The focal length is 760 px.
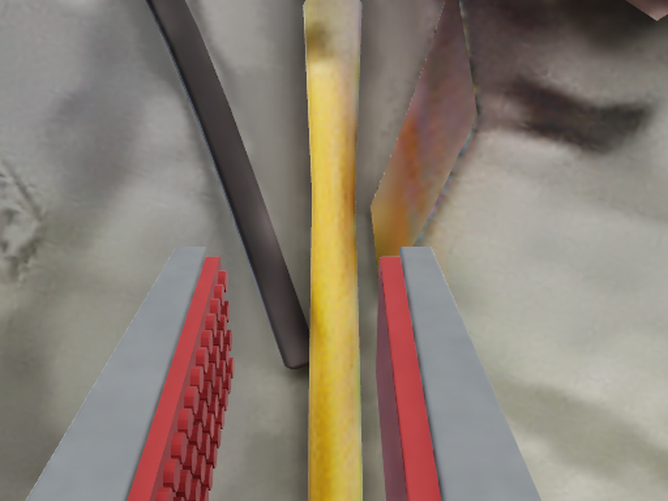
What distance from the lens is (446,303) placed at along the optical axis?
96 millimetres

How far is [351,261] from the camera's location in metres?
0.136

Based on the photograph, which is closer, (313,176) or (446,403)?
(446,403)

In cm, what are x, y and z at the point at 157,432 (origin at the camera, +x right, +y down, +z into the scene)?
(-1.8, 1.8, 7.6)

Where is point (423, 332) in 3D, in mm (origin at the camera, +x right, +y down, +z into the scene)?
(11, 10, 91)

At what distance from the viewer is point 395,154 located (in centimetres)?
13.9

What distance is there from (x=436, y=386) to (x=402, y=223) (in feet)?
0.203

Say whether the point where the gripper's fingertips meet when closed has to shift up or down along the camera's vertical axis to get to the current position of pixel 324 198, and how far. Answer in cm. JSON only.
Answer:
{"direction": "up", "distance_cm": 2.0}

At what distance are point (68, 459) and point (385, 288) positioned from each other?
0.046 meters

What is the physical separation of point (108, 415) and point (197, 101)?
7.7 cm

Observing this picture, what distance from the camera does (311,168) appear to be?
13.7 centimetres

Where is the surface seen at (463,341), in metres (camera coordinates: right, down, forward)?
(0.015, 0.011, 0.089)

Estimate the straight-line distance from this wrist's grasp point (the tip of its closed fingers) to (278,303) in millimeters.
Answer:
27

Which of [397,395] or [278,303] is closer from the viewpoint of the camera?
[397,395]

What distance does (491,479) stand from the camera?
0.226 feet

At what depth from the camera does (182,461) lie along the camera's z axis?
7.7 cm

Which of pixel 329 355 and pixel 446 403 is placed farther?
pixel 329 355

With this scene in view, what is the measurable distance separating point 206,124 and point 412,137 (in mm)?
38

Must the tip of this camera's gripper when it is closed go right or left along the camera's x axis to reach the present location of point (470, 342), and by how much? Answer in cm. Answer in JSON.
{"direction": "right", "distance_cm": 2.0}

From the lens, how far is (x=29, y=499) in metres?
0.067

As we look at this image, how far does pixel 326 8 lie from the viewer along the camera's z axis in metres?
0.133

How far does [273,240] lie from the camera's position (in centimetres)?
14.1

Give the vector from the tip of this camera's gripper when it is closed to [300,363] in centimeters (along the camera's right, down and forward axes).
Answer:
(-0.2, 1.0, 2.7)

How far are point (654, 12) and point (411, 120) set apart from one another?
45 millimetres
